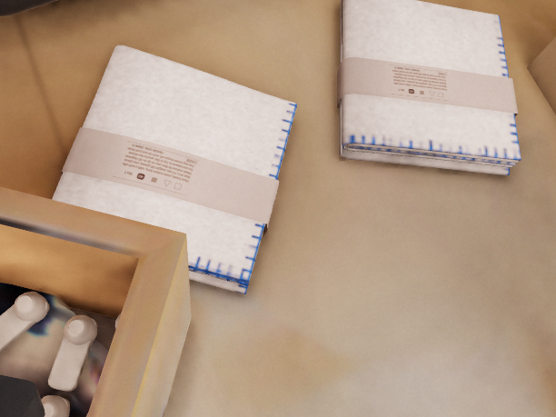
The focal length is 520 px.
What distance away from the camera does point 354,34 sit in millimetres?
503

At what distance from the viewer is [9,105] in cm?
45.4

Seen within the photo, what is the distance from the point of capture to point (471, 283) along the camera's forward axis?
45.4 cm

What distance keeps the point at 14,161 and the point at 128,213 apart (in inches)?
4.61

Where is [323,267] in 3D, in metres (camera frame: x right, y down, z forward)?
(0.039, 0.051, 0.440)

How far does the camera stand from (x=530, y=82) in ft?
1.81

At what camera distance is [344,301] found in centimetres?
43.1

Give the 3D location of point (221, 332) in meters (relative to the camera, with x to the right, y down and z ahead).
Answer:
(-0.045, 0.099, 0.407)

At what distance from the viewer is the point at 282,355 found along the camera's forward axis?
1.335ft

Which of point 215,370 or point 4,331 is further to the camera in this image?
point 215,370

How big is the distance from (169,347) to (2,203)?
0.12 m

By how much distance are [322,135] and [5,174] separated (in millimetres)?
277

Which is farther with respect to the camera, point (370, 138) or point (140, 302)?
point (370, 138)

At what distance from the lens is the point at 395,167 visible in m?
0.49

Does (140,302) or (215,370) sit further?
(215,370)

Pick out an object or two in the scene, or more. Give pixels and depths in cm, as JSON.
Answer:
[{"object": "folded white cloth", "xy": [153, 121], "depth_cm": 43.5}, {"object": "small white knobbed bar", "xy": [74, 340], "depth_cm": 31.9}]

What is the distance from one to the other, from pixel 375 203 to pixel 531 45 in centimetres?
27.8

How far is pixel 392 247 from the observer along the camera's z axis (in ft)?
1.50
